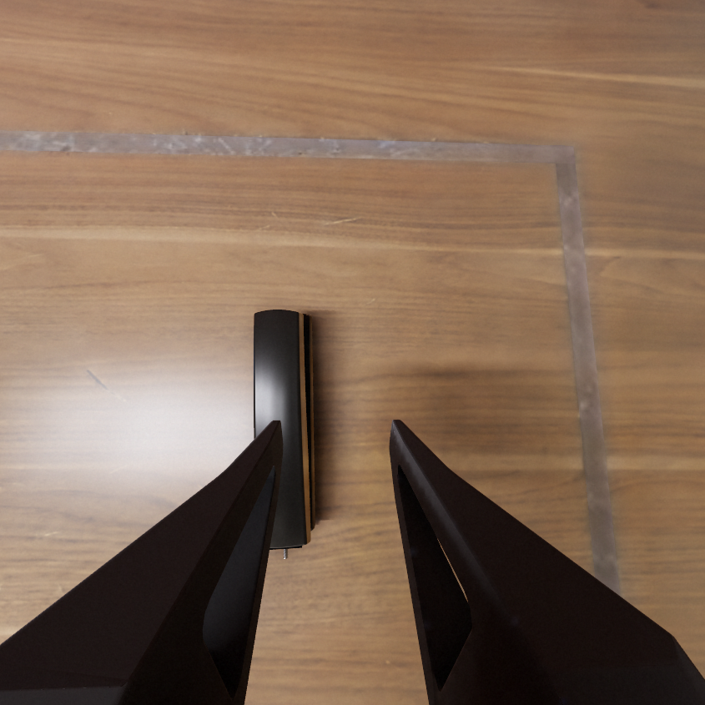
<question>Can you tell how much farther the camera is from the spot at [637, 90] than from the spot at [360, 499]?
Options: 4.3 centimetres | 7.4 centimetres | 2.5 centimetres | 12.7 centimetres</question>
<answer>4.3 centimetres</answer>
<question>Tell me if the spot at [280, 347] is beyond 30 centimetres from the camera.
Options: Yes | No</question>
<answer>No</answer>
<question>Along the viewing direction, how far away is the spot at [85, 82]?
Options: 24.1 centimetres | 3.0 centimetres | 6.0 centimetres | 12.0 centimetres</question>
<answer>24.1 centimetres</answer>
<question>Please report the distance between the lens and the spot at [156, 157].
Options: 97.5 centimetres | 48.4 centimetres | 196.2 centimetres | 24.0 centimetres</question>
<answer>24.0 centimetres</answer>
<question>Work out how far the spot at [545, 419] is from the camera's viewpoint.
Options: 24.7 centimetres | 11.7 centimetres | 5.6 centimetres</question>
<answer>24.7 centimetres</answer>
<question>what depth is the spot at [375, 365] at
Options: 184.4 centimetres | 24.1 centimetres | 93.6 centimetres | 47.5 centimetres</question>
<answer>24.1 centimetres</answer>
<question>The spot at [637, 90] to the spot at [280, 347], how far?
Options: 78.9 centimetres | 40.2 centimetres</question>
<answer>40.2 centimetres</answer>
